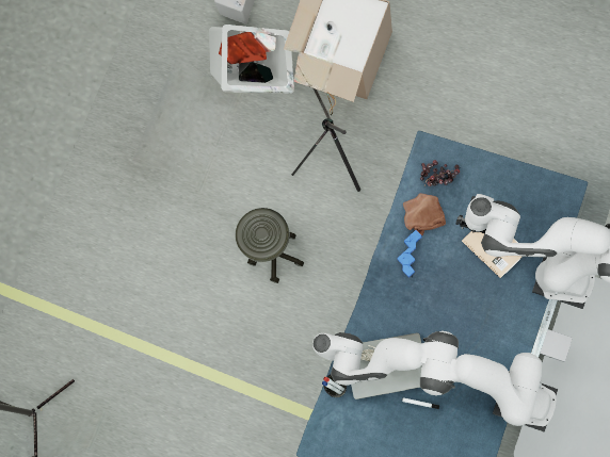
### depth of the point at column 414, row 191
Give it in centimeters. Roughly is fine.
416

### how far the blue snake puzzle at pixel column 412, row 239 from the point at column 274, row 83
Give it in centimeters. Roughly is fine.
125

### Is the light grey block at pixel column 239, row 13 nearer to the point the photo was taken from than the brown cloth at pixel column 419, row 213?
No

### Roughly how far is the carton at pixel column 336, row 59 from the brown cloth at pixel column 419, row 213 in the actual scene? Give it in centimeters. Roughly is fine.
104

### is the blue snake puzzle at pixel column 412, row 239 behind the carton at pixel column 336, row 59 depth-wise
No

